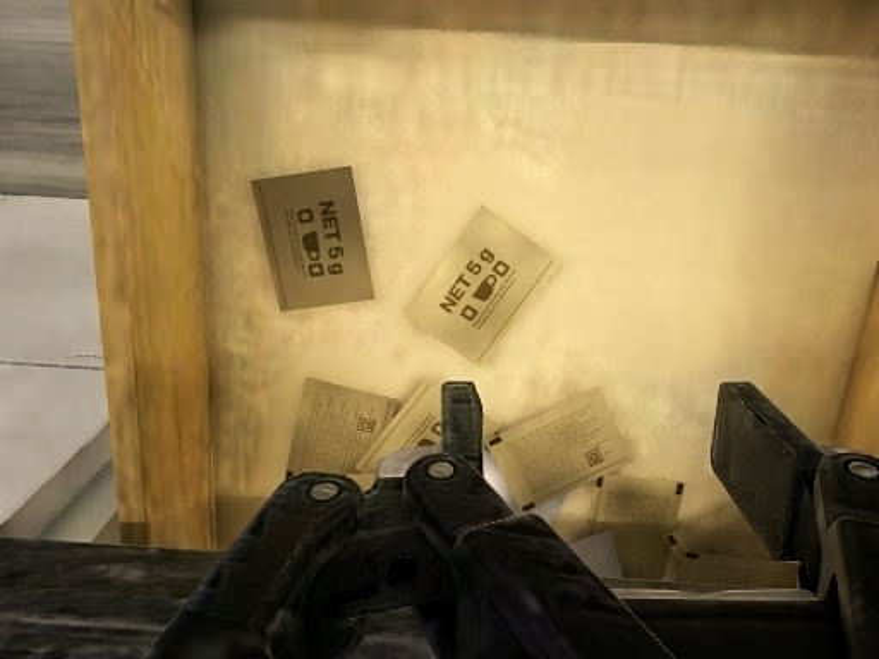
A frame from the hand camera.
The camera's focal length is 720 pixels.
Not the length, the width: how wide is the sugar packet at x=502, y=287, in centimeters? The true width of the sugar packet at x=502, y=287 is 4.4 centimeters.
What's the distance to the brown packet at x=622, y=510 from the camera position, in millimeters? The range from the camera to the brown packet at x=622, y=510 is 369 millimeters.
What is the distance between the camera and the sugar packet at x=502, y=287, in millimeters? From the viewpoint of this photo, the sugar packet at x=502, y=287 is 334 millimeters away.
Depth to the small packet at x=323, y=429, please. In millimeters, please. The camera sees the small packet at x=323, y=429 at a depth of 359 millimeters.
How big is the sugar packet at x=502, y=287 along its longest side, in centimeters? The object referred to as the sugar packet at x=502, y=287 is roughly 6.4 centimeters long.
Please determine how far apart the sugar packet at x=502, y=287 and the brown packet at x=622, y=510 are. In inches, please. A string stretched from the sugar packet at x=502, y=287 to the brown packet at x=622, y=510 would measure 5.3 inches.
